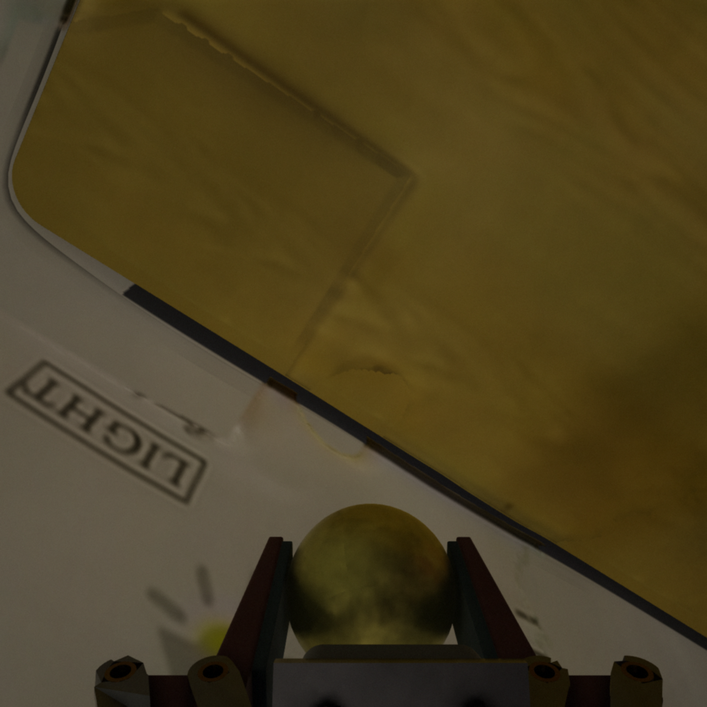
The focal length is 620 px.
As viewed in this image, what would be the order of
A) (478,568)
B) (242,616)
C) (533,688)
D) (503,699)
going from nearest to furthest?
(503,699), (533,688), (242,616), (478,568)

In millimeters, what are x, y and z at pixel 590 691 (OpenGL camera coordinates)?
(47, -68, -124)

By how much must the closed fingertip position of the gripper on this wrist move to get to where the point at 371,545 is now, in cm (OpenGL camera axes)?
(0.0, 1.6, 3.1)

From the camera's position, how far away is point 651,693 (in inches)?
4.61

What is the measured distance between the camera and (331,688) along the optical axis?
0.214 ft

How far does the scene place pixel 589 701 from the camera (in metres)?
0.121

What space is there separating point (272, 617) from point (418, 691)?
94 mm

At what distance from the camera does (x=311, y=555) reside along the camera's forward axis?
16.8 cm

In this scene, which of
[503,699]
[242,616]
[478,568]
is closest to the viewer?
[503,699]

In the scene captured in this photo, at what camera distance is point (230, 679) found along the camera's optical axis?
121mm

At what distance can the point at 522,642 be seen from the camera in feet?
0.459

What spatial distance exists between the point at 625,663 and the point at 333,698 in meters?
0.087

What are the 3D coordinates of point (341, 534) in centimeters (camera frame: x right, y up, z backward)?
(-0.3, -4.9, -16.8)

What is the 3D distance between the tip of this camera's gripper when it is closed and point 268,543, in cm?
3.3

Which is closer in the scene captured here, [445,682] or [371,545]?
[445,682]

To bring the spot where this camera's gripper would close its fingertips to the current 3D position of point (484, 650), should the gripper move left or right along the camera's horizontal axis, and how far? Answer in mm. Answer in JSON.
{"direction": "right", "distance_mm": 24}

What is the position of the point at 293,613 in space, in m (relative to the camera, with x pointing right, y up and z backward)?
(-0.016, -0.070, -0.168)

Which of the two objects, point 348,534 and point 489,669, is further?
point 348,534

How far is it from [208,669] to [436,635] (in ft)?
0.210

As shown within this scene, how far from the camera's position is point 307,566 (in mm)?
167

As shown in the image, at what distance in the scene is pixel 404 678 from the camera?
0.065 m

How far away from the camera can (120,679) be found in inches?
4.75

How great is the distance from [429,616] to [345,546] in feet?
0.092

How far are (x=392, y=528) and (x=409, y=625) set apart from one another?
2.4 centimetres

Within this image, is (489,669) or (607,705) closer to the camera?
(489,669)
